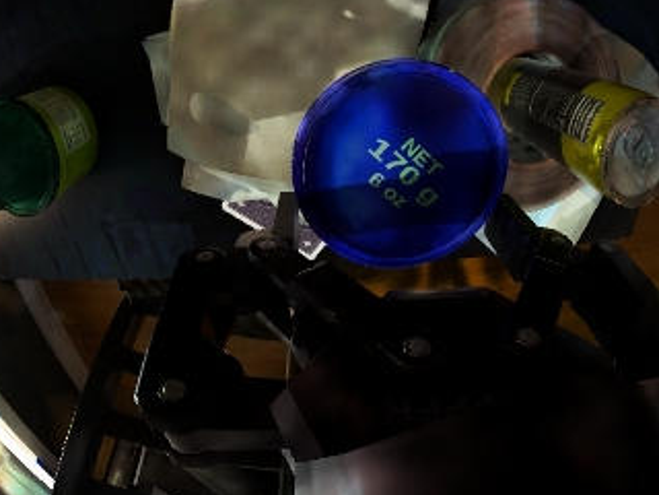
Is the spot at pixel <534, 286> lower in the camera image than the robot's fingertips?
yes
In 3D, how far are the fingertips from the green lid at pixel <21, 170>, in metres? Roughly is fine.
0.25
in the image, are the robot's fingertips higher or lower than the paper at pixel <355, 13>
lower
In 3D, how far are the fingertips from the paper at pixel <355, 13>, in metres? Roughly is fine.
0.14
